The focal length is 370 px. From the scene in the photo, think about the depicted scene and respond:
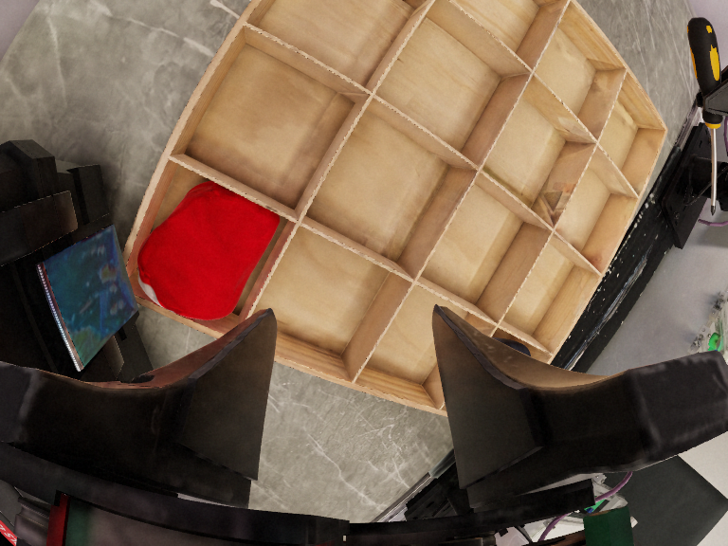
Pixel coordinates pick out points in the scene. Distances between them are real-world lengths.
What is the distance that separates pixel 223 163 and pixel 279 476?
0.37 meters

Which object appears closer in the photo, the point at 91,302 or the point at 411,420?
the point at 91,302

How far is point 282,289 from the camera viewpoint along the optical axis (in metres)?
0.33

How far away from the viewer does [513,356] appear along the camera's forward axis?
0.09 meters

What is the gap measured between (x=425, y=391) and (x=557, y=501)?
34.4cm

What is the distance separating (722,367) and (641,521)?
5.454ft

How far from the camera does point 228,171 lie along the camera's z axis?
28.5cm

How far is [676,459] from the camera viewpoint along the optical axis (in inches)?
36.67

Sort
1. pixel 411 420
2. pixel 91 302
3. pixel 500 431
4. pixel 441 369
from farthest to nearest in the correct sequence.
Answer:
pixel 411 420
pixel 91 302
pixel 441 369
pixel 500 431

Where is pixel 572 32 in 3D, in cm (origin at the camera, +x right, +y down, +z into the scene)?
(23.0, -26.5, 30.3)

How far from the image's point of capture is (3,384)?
3.4cm

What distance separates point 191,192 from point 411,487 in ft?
1.63

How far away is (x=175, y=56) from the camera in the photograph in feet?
0.80

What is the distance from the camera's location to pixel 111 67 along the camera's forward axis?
229mm

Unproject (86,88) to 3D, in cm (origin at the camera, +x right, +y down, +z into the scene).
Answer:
(-23.9, -15.9, 22.8)

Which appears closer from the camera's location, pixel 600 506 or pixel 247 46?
pixel 247 46

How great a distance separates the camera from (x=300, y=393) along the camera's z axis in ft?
1.24
